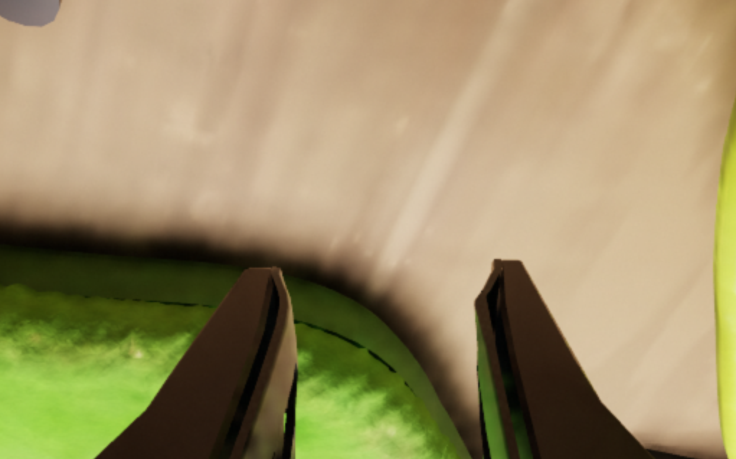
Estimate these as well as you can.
### does the camera sit more than 10 cm from the spot at (79, 62)
(1) No
(2) Yes
2

### Tell me the distance from the viewpoint to the spot at (120, 74).
(1) 23.2 cm
(2) 50.8 cm
(3) 111.4 cm
(4) 244.3 cm
1

### Give me the depth of the spot at (82, 354).
(1) 25.1 cm
(2) 15.3 cm
1

### Estimate how far the spot at (82, 354) lies from the spot at (133, 166) in the physical scene.
(1) 3.9 cm
(2) 2.3 cm
(3) 1.4 cm
(4) 0.8 cm
1

### What's the range from the camera to the spot at (177, 348)?
(1) 54.9 cm
(2) 11.7 cm
(3) 118.6 cm
(4) 25.4 cm
4

### Compute the norm of the vector from the spot at (715, 199) to the spot at (120, 74).
(1) 12.2 cm
(2) 22.2 cm
(3) 40.3 cm
1

